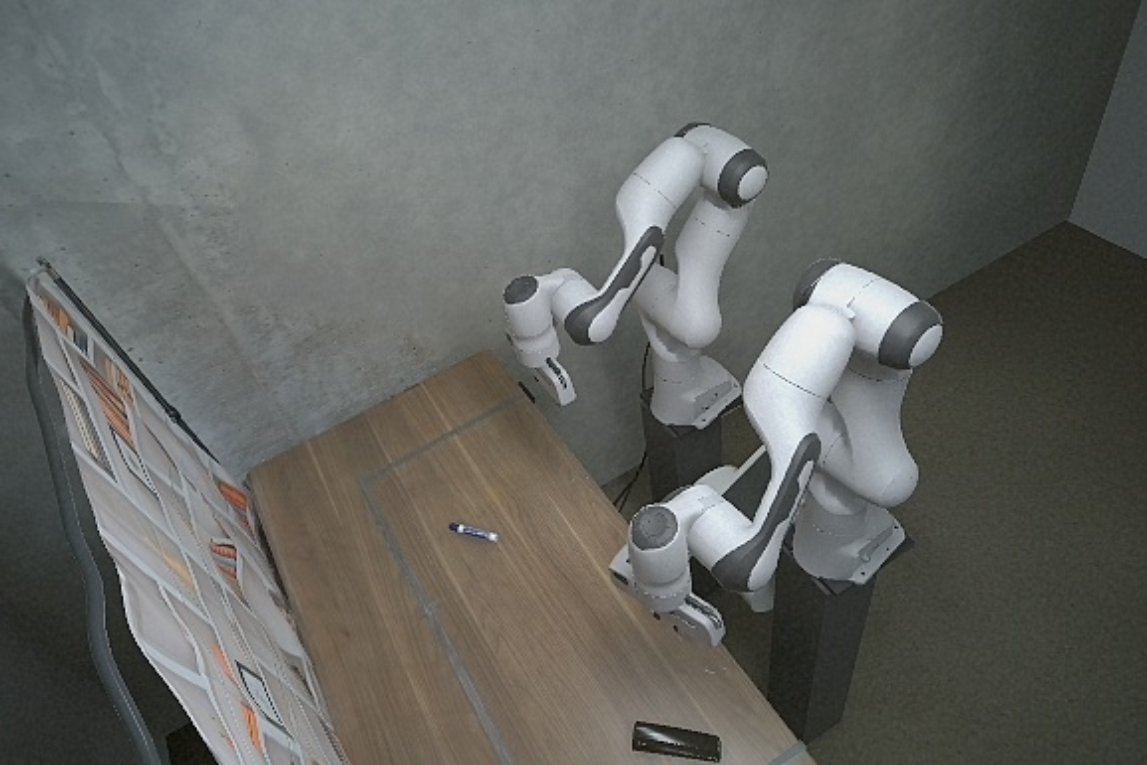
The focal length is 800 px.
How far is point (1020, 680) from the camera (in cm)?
220.4
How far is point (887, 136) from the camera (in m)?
2.540
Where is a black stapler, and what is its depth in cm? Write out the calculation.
Position in the image: (664, 740)
Edge pixels: (632, 735), (721, 748)
Size in pixels = sqrt((721 - 632)^2 + (748 - 735)^2) = 90 px
Real size: about 15.4 cm
Depth = focal length * real size / size in pixels = 800 * 15.4 / 90 = 136.9 cm
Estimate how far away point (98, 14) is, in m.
1.396
